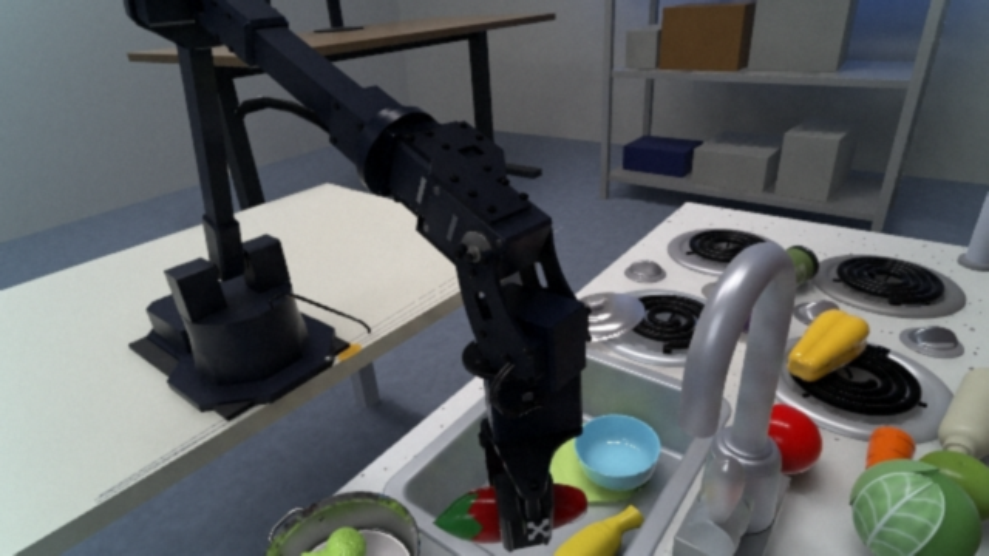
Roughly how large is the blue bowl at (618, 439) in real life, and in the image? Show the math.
Real size ≈ 7.5 cm
Opposite edges: (576, 453), (659, 453)
Size in the image = 659 - 576 = 83 px
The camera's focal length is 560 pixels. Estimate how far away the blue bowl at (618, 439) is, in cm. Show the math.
Depth = focal length * real size / size in the image = 560 * 7.5 / 83 = 50.6 cm
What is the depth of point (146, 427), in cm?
50.2
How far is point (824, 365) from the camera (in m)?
0.48
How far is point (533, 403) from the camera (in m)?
0.28
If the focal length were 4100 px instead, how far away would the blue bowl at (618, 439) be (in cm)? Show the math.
Depth = focal length * real size / size in the image = 4100 * 7.5 / 83 = 370.5 cm
